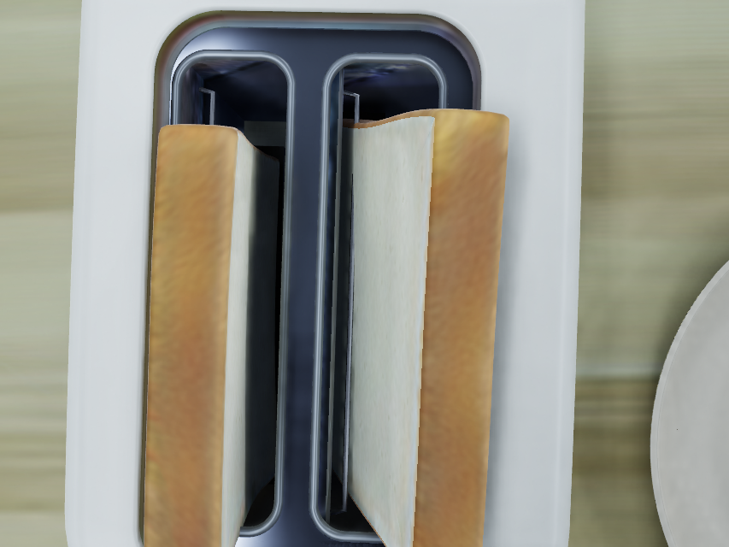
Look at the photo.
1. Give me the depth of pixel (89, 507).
21.4 cm
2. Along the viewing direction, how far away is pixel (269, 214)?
27.1 cm
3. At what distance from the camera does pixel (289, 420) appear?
22.3 cm
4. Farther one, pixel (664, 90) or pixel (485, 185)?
Pixel (664, 90)
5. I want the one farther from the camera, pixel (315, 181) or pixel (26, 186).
Pixel (26, 186)
